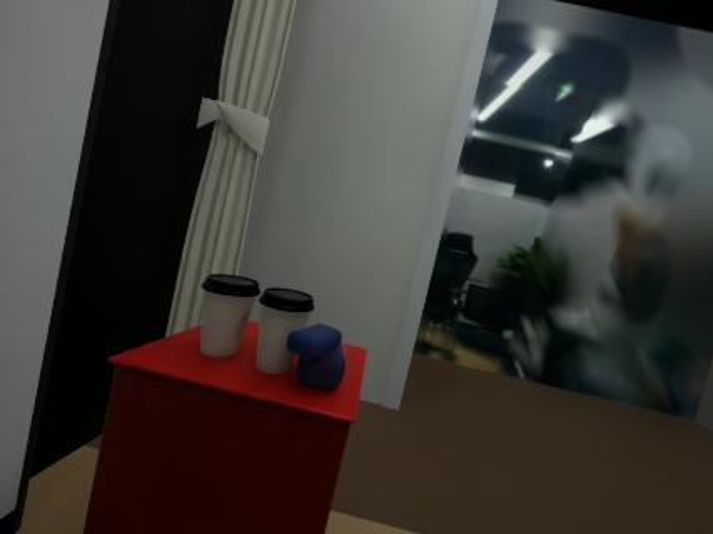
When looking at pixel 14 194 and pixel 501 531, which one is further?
pixel 501 531

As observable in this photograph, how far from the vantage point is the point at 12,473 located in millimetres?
614

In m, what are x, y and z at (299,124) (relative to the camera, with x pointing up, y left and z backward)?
(0.807, 0.308, -1.441)

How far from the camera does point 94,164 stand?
2.405 feet

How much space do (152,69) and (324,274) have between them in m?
1.011

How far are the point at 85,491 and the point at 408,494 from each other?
97.8 cm

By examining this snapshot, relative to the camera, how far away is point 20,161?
50.7 cm

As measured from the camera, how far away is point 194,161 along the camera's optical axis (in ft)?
3.435

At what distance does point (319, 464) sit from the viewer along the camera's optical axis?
0.327 metres

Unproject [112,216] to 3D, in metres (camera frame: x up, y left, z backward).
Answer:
(0.154, 0.722, -0.809)

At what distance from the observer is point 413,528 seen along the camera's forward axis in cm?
79.5

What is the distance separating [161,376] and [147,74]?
93.3 cm

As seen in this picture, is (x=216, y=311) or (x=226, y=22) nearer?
(x=216, y=311)

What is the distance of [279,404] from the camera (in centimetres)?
32.6

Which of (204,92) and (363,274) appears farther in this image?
(363,274)

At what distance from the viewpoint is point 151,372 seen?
34.9 cm

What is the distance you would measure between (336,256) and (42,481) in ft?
3.982
